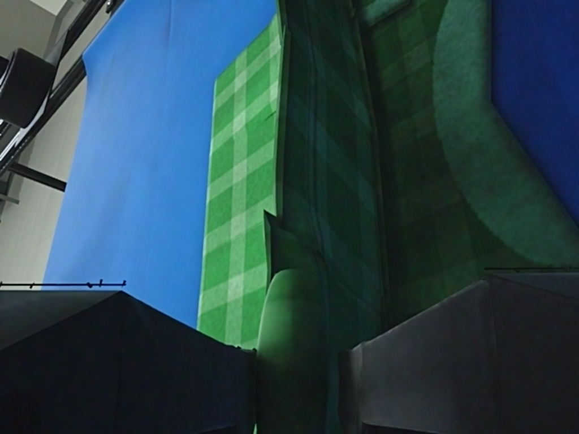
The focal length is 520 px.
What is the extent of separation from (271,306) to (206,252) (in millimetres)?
237

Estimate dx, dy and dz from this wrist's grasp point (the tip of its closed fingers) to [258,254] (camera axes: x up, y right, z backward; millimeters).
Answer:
(10, -19, -183)

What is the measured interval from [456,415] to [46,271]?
24.42 inches

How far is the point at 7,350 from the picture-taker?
23 millimetres

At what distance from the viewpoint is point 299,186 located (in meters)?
0.155

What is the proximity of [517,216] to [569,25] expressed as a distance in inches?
3.28

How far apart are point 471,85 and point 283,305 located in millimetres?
169

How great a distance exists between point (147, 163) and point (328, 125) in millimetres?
323

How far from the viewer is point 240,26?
0.437 m

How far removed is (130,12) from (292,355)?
67.5 cm

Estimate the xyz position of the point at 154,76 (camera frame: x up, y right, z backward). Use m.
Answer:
(0.149, -0.143, -0.552)

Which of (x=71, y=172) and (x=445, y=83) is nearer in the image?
(x=445, y=83)

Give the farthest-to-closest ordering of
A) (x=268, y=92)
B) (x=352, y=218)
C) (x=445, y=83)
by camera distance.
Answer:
(x=268, y=92), (x=445, y=83), (x=352, y=218)

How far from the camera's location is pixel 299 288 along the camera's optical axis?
0.332 feet

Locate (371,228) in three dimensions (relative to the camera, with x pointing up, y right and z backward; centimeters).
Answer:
(-0.4, 3.2, -20.1)

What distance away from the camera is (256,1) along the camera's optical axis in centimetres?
43.0

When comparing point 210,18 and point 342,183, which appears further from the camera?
point 210,18

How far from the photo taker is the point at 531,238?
182 mm

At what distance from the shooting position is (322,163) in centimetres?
17.7

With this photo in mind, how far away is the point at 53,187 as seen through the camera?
1.326 m

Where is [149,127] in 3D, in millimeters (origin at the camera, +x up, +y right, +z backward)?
(87, -137, -509)

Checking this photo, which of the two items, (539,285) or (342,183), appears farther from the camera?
(342,183)

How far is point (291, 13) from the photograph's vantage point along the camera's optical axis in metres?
0.196

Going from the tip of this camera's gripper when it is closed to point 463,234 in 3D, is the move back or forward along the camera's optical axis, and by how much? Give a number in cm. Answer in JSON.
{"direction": "forward", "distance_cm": 9.7}

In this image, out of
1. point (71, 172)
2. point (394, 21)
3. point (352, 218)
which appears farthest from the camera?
point (71, 172)

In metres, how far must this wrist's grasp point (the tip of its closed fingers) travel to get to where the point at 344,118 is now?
0.126

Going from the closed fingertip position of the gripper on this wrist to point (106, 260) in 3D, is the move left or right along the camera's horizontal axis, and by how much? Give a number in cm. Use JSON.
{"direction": "left", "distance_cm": 16.7}
